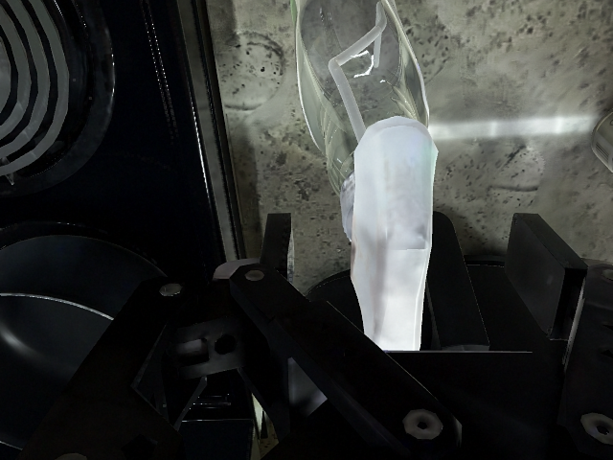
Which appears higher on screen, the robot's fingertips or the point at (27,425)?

the robot's fingertips

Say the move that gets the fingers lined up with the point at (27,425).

10.6 inches left, 10.5 inches down

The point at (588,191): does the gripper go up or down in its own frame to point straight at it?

down

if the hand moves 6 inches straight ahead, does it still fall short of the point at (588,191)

yes

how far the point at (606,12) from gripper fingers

12.2 inches

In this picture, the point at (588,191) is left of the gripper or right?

right

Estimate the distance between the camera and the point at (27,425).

17.5 inches

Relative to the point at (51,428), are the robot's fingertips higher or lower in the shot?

higher

